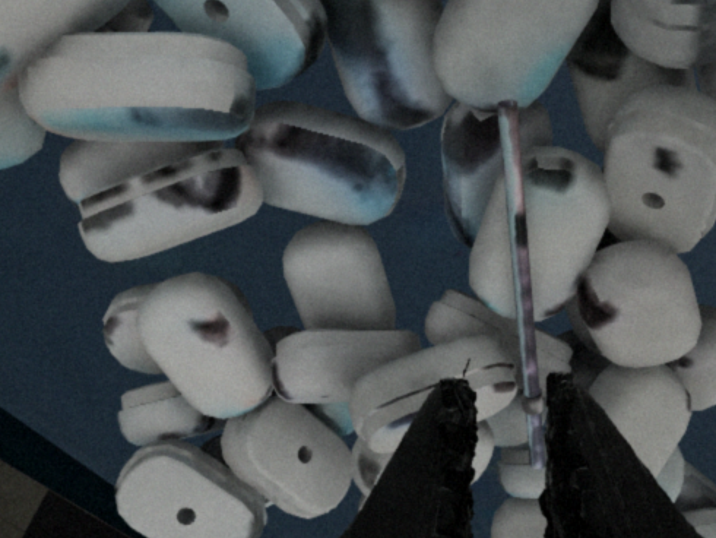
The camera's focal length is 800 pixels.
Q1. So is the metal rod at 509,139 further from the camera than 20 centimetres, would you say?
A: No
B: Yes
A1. A

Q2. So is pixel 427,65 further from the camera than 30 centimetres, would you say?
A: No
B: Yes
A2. A

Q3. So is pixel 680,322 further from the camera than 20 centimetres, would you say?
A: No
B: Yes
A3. A

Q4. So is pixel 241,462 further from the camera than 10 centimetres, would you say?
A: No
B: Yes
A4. B

